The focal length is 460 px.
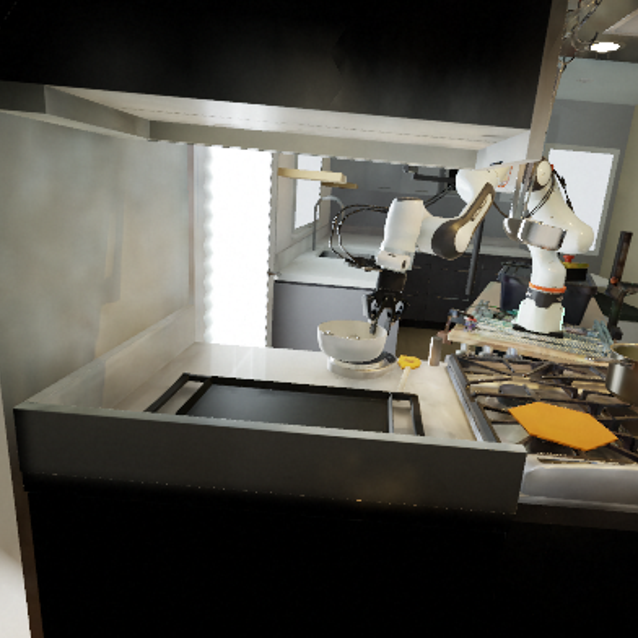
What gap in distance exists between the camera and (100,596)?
0.80 m

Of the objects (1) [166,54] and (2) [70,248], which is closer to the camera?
(1) [166,54]

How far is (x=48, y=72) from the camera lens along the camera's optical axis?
595mm

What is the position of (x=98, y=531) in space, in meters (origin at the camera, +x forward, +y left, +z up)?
(0.763, 0.337, -0.331)

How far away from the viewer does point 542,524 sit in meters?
0.70

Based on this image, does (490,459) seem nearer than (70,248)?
Yes

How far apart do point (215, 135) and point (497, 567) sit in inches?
34.26

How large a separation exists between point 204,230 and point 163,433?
824mm

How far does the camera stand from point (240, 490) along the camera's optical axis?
2.350ft

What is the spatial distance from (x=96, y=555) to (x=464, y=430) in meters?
0.67

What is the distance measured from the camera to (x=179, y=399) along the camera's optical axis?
99.9cm

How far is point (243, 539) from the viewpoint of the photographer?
0.74 meters

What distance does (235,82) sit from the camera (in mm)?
572

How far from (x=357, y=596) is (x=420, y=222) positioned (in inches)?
32.05

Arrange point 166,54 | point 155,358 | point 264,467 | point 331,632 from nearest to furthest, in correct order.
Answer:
point 166,54
point 264,467
point 331,632
point 155,358

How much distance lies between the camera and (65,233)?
79.7 cm

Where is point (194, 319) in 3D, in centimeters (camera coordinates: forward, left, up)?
(134.6, 34.0, -0.3)
